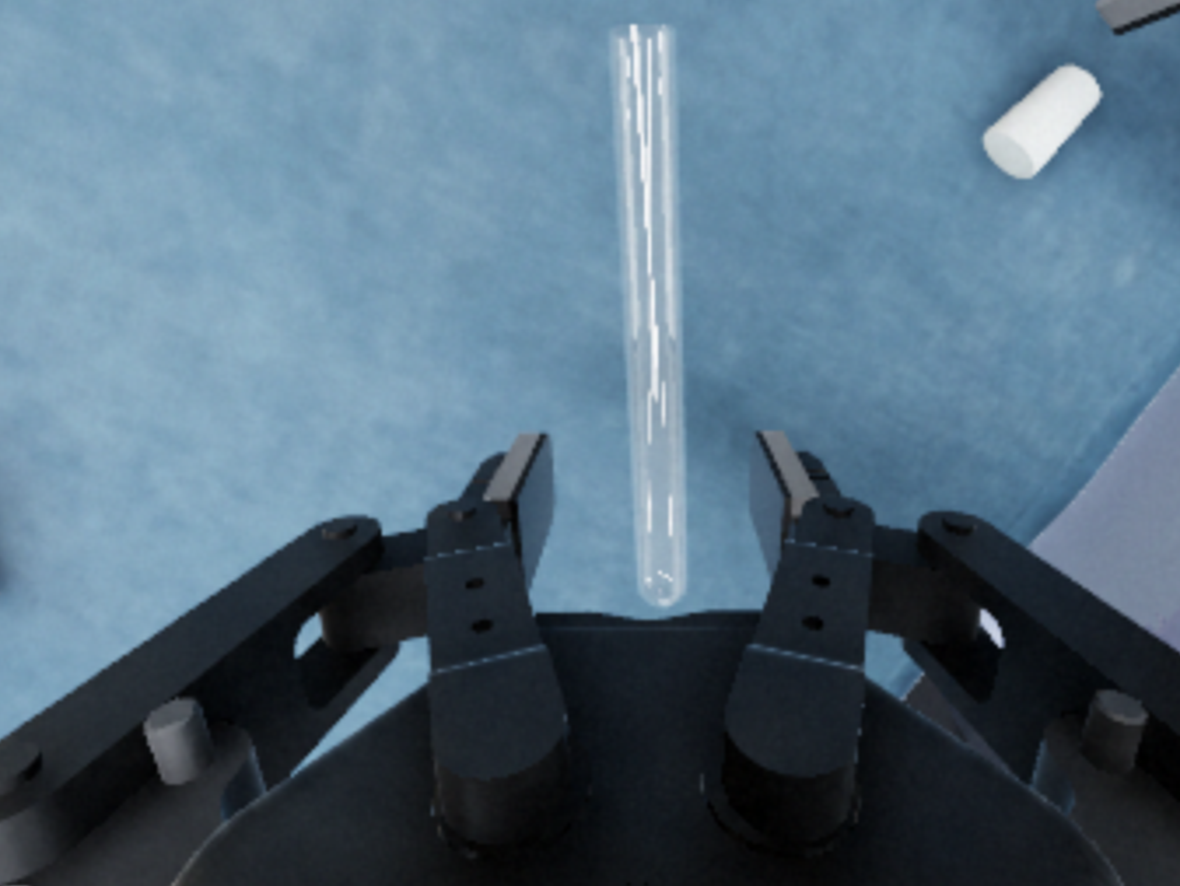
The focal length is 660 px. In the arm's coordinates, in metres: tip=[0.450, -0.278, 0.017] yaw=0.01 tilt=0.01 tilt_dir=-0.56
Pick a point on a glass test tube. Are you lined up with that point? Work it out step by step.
Glass test tube: pixel (663, 499)
Spot straight below the gripper: (651, 389)
Gap right in the picture ≈ 0.004 m
Gap up in the picture ≈ -0.040 m
Picture right, in the arm's axes = (cos(yaw), sin(yaw)) = (cos(0.01), sin(0.01)) = (1.000, 0.010)
Picture up, in the arm's axes = (-sin(yaw), cos(yaw)) = (-0.010, 1.000)
Move = gap right × picture right + gap up × picture up = 0.004 × (1.000, 0.010) + (-0.040) × (-0.010, 1.000) = (0.004, -0.040) m
Goal = tip + move = (0.450, -0.278) + (0.004, -0.040) = (0.454, -0.318) m
Length of the move = √(0.004² + (-0.040)²) = 0.040 m
Lined up (within 0.02 m)? 0.040 ≥ 0.02, so no
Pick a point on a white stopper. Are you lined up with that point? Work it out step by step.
White stopper: pixel (1066, 99)
Spot straight below the gripper: (651, 389)
Gap right in the picture ≈ 0.121 m
Gap up in the picture ≈ 0.087 m
Picture right, in the arm's axes = (cos(yaw), sin(yaw)) = (cos(0.01), sin(0.01)) = (1.000, 0.010)
Picture up, in the arm's axes = (-sin(yaw), cos(yaw)) = (-0.010, 1.000)
Move = gap right × picture right + gap up × picture up = 0.121 × (1.000, 0.010) + 0.087 × (-0.010, 1.000) = (0.120, 0.088) m
Goal = tip + move = (0.450, -0.278) + (0.120, 0.088) = (0.570, -0.190) m
Length of the move = √(0.120² + 0.088²) = 0.149 m
Lined up (within 0.02 m)? 0.149 ≥ 0.02, so no
